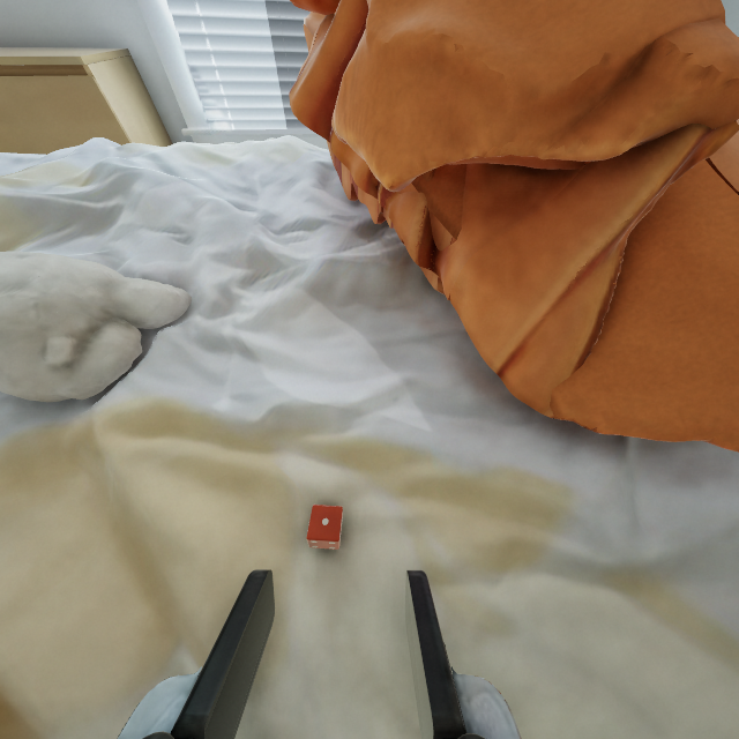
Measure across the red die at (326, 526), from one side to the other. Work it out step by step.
True size ≈ 1.6 cm
Opposite edges: (308, 525), (341, 528)
Size in pixels = √((341 - 308)² + (528 - 525)²) = 33 px
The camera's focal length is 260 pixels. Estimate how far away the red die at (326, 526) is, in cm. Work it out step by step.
Depth = focal length · true size / size in pixels = 260 · 1.6 / 33 = 12.6 cm
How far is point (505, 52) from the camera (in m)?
0.090
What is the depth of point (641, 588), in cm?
12.0
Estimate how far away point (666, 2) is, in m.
0.081
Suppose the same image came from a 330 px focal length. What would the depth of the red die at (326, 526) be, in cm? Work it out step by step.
Depth = focal length · true size / size in pixels = 330 · 1.6 / 33 = 16.0 cm
